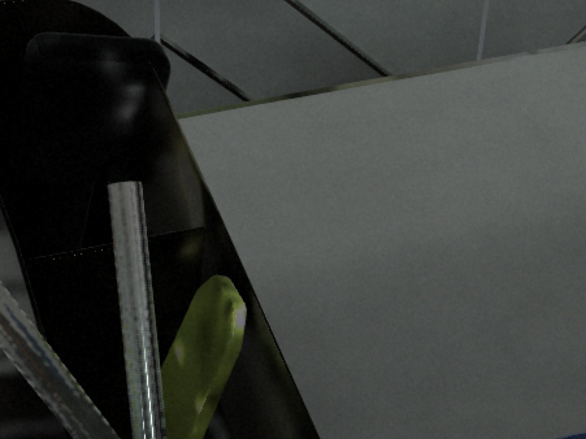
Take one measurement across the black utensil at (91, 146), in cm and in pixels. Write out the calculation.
Actual span ≈ 3.8 cm
Endpoints: (11, 133), (141, 155)
Apparent span = sqrt((141 - 11)^2 + (155 - 133)^2) = 132 px
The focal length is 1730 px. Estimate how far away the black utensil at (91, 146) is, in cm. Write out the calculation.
Distance = focal length * actual span / apparent span = 1730 * 3.8 / 132 = 49.8 cm
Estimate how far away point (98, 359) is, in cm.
46.3
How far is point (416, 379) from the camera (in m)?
0.624
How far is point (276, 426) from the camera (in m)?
0.415
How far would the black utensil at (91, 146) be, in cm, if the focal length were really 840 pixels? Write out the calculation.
Distance = focal length * actual span / apparent span = 840 * 3.8 / 132 = 24.2 cm
